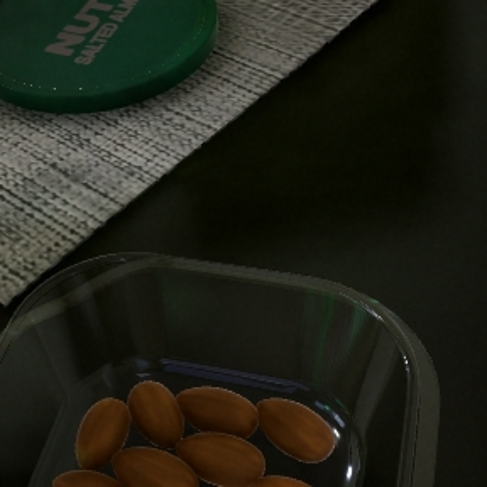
the almond seen at column 144, row 403 aperture needed: 0.011 meters
the almond seen at column 144, row 403 observed depth: 0.211 meters
